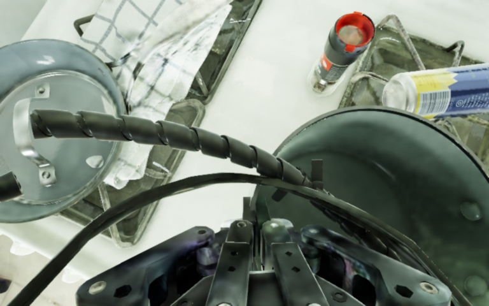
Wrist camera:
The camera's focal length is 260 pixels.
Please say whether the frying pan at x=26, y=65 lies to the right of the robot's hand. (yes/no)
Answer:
No.
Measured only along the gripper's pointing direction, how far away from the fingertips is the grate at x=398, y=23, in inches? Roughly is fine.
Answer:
About 8 in.
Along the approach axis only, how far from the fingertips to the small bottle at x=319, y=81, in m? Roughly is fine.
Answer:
About 0.18 m.
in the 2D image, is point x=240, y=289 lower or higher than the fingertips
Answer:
Lower.
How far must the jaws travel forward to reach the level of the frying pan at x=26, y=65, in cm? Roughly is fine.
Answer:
About 17 cm.
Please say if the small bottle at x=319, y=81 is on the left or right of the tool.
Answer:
Right.
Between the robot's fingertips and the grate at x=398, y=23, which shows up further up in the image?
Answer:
The grate at x=398, y=23.
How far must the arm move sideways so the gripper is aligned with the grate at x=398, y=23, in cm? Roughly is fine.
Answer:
Right by 20 cm.
